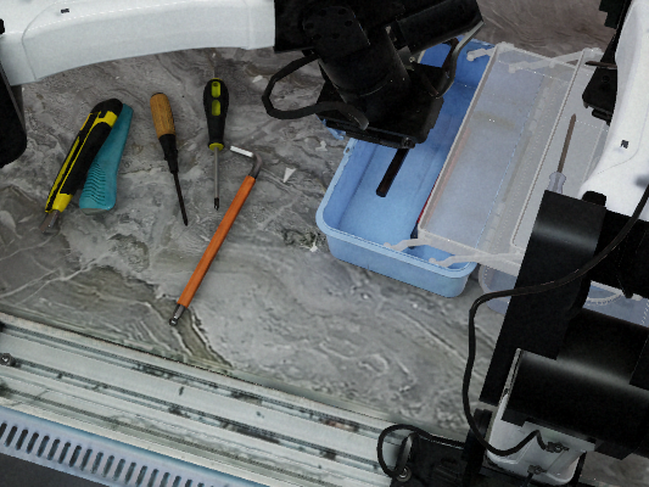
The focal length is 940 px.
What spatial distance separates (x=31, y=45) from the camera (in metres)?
0.598

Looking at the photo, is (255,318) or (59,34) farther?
(255,318)

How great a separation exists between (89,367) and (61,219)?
17.0 cm

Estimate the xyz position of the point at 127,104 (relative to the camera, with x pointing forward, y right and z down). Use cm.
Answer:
(104.5, -21.9, -15.5)

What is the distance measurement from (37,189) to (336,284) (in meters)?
0.339

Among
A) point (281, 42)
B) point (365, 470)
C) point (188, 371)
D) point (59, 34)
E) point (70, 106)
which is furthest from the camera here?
point (70, 106)

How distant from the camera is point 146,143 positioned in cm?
101.9

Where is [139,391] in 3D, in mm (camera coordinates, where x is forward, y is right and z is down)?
(889, -175, 140)

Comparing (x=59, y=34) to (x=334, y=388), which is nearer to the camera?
(x=59, y=34)

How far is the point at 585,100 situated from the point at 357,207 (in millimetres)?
298

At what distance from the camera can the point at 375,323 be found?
907 mm

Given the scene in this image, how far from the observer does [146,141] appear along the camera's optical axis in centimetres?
102.0

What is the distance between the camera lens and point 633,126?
0.464 m

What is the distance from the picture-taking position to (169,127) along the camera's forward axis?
100.5 centimetres

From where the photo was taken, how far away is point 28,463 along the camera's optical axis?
86.2 centimetres

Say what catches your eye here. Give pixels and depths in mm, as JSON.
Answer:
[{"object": "clear handled screwdriver", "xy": [554, 184], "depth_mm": 829}, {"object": "dark hex key", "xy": [397, 157], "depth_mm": 862}, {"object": "orange handled screwdriver", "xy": [160, 113], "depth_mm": 1009}, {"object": "teal utility knife", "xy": [95, 189], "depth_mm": 975}]

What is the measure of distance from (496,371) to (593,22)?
715 millimetres

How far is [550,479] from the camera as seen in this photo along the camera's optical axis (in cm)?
65.5
